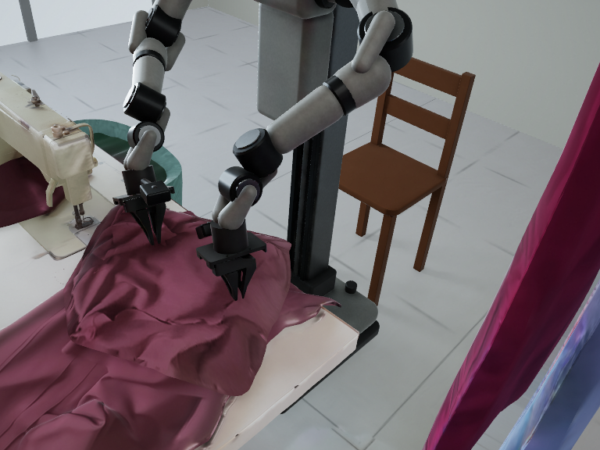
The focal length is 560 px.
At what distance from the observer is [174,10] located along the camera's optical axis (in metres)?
1.204

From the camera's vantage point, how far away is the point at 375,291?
6.707ft

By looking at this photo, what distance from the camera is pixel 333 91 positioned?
0.868 metres

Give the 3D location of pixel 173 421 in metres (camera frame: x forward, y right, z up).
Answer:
(0.808, -0.183, -0.284)

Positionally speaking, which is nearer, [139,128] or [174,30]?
[139,128]

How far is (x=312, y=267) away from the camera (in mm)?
1764

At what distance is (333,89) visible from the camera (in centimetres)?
86.7

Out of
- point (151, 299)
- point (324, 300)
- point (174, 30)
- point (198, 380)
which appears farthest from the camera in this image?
point (174, 30)

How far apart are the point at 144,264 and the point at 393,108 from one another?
1310 millimetres

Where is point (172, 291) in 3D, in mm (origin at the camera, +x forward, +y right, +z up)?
(969, -221, -114)

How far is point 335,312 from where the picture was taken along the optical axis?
179.9 cm

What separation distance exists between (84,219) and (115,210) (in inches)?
3.16

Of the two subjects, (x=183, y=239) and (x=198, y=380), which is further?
(x=183, y=239)

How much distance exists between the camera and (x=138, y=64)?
3.620 feet

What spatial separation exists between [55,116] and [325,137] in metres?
0.671

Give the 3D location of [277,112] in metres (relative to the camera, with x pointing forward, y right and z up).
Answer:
(1.367, -0.054, 0.275)

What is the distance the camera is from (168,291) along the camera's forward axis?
96.7 centimetres

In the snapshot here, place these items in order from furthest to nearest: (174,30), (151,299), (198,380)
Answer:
1. (174,30)
2. (151,299)
3. (198,380)

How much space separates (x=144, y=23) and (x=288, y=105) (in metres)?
0.361

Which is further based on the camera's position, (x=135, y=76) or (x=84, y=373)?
(x=135, y=76)

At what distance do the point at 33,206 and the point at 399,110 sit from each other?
51.84 inches

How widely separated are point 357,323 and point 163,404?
103.0cm

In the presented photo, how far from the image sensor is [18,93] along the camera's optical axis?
115.1cm
